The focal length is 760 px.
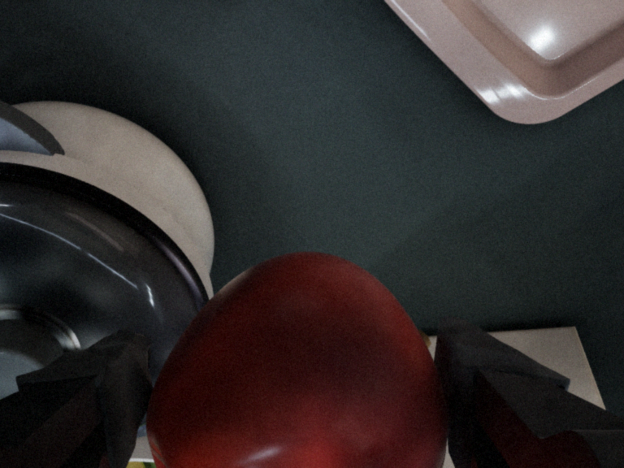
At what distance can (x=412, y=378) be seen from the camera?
0.13m

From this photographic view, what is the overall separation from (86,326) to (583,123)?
0.593 ft

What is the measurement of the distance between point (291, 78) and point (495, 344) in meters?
0.15

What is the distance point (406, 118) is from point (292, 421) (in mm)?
162

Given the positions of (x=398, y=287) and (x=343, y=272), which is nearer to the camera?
(x=343, y=272)

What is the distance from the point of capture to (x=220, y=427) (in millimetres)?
130

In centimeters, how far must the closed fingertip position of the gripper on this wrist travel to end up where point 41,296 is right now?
10.1

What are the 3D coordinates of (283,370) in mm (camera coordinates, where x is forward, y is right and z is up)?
(130, -5, -23)

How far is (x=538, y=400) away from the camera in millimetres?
115

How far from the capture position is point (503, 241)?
29.9 centimetres

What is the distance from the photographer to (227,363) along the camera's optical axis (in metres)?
0.13

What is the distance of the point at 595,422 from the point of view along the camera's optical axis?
106 mm

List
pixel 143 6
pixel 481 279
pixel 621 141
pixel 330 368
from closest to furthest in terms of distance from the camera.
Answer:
pixel 330 368, pixel 143 6, pixel 621 141, pixel 481 279

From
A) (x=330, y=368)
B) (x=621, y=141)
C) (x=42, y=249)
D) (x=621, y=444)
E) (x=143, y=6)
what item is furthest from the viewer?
(x=621, y=141)

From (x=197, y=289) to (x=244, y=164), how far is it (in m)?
0.06

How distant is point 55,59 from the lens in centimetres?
25.7

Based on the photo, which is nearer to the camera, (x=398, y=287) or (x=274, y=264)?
(x=274, y=264)

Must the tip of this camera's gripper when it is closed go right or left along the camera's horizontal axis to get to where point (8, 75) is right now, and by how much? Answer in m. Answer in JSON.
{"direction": "left", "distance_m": 0.100}

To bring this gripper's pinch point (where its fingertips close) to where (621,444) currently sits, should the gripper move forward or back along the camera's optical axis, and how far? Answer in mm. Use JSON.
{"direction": "back", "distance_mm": 74}

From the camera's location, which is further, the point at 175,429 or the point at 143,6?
the point at 143,6

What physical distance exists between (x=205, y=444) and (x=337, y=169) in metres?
0.16

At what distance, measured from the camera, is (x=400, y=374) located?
132mm

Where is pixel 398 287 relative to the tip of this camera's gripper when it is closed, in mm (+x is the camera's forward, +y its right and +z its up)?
(154, 39, 3)

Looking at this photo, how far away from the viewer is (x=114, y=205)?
0.22m

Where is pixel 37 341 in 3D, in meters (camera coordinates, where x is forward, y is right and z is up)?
(0.225, -0.081, -0.032)

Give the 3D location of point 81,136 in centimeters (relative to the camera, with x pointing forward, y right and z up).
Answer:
(24.3, -7.3, 3.1)

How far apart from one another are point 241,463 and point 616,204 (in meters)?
0.21
